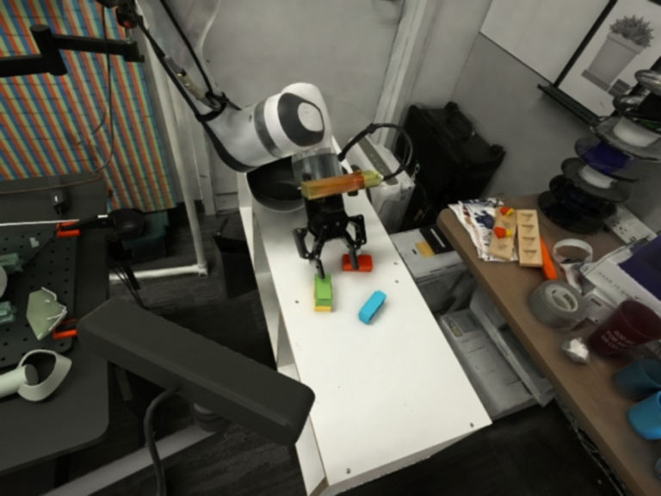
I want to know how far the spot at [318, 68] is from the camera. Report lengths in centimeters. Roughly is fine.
about 160 centimeters
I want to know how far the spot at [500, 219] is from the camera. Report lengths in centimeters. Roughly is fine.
about 105 centimeters
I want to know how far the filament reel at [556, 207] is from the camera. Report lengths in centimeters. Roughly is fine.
about 114 centimeters
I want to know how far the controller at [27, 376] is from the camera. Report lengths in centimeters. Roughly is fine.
about 51 centimeters
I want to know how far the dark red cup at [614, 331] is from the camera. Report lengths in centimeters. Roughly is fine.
about 75 centimeters
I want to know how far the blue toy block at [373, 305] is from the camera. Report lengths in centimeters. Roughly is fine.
about 68 centimeters
